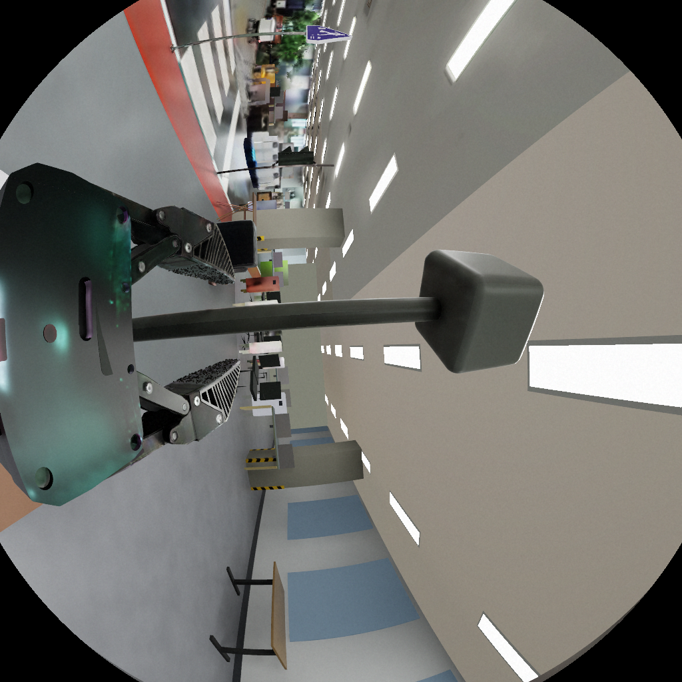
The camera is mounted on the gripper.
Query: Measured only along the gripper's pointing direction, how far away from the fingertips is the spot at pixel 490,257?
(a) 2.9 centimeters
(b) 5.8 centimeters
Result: (a) 2.9 centimeters
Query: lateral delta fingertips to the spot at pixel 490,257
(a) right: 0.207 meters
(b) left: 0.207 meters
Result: (a) right: 0.207 meters
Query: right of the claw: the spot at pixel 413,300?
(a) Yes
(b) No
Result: (a) Yes
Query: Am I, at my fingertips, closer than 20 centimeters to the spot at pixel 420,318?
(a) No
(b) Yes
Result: (b) Yes
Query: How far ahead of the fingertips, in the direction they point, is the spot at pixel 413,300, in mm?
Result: 7 millimeters
